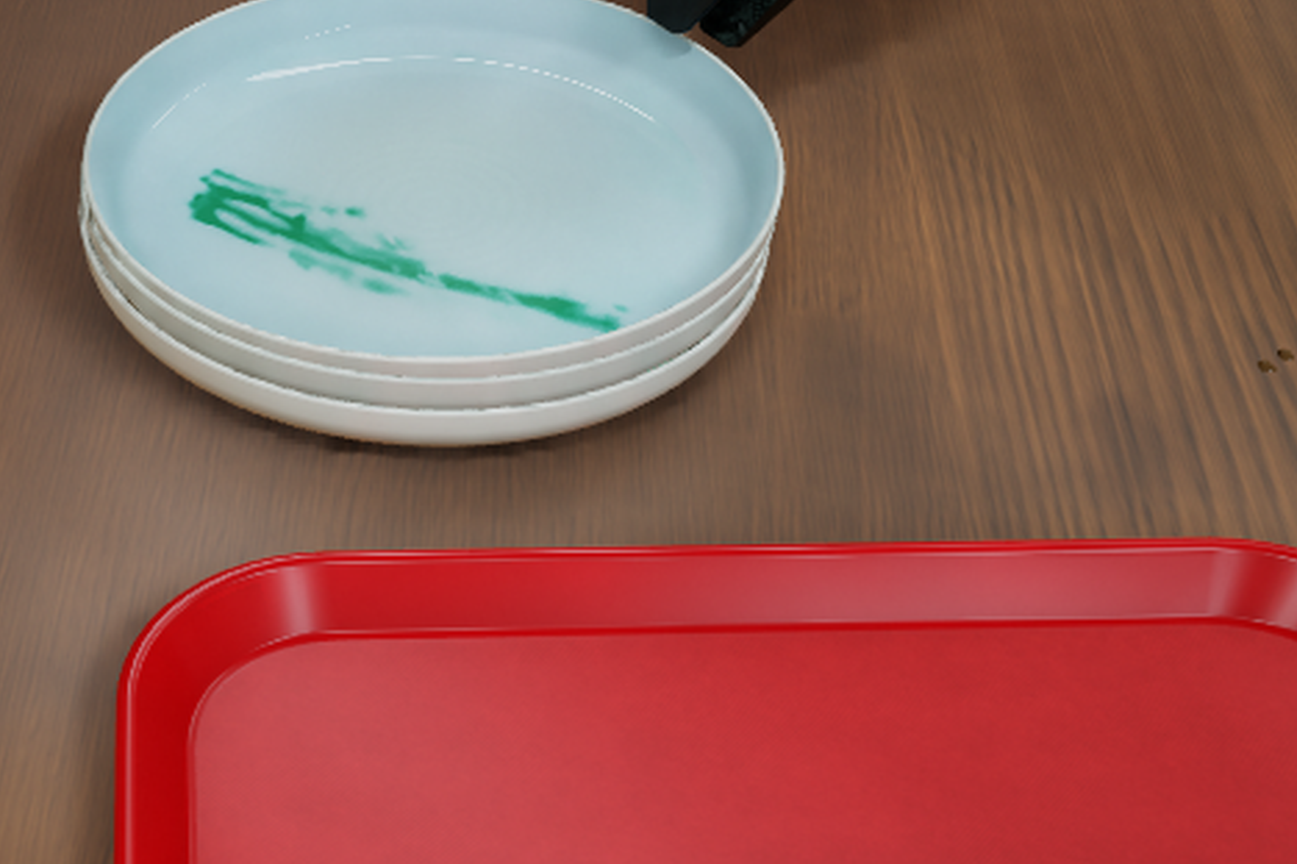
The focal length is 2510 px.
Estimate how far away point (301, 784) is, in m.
0.54
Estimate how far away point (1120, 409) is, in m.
0.65
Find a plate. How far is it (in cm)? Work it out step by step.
Position in the image: (545, 187)
Edges: (83, 176), (782, 176)
Apparent size = 782 − 83 = 699 px
Actual size ≈ 18.6 cm
Distance = focal length × actual size ÷ apparent size = 2510 × 18.6 ÷ 699 = 66.8 cm
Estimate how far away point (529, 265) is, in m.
0.65
